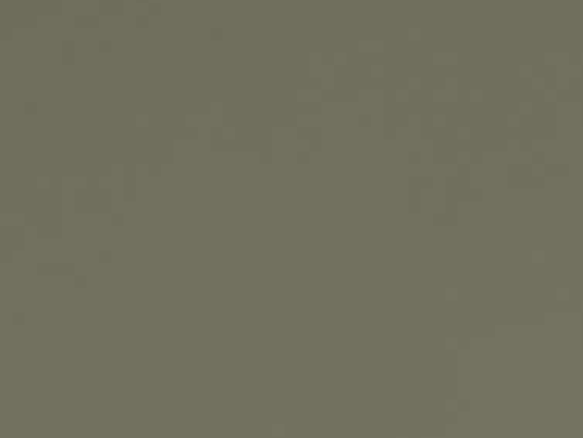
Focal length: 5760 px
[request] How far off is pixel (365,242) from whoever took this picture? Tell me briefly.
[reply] I'd say 5.0 ft.
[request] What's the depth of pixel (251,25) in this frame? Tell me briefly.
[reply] About 5.1 ft from the camera.
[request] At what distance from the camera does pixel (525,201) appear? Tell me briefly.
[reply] About 5.0 ft.
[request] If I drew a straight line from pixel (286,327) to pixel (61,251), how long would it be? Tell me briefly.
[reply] It comes to 0.2 ft.
